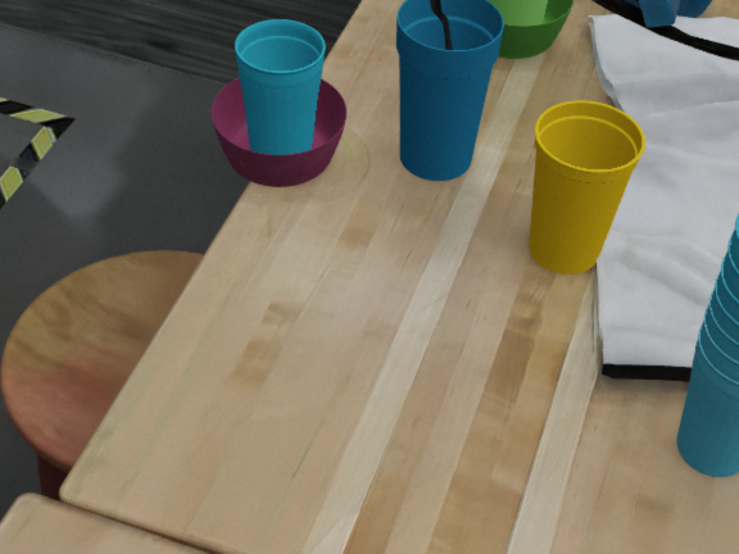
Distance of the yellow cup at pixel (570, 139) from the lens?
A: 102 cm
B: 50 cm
A
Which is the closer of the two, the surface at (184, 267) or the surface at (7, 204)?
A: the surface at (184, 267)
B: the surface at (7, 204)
A
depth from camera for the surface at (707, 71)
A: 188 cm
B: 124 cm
B
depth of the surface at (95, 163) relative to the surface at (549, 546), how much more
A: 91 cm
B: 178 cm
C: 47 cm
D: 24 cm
B
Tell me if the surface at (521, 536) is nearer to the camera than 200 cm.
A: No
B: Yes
B
